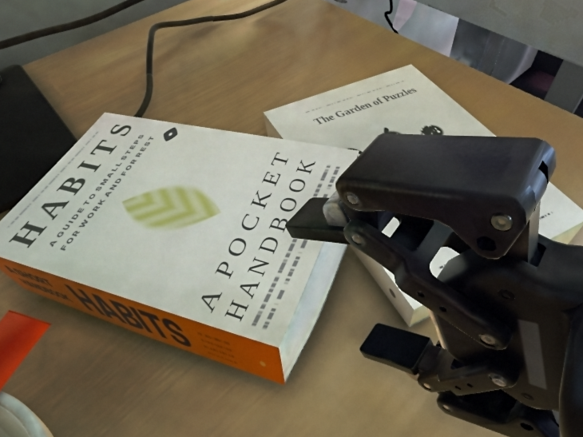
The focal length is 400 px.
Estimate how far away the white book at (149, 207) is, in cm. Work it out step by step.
Real size: about 21.9 cm
Edges: (48, 171), (336, 273)
Size in the image = sqrt((336 - 48)^2 + (273 - 171)^2) = 306 px
Distance from the camera = focal length * real size / size in the image = 400 * 21.9 / 306 = 28.6 cm
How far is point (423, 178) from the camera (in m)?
0.110
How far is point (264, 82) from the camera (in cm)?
44.1
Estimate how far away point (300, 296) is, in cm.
21.7
